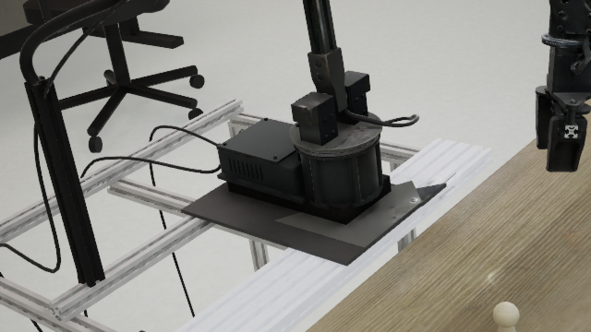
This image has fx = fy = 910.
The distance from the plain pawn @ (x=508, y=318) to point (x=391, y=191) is 34.5 centimeters.
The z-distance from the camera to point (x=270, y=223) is 100.6 centimeters.
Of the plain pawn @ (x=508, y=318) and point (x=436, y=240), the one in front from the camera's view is the plain pawn @ (x=508, y=318).
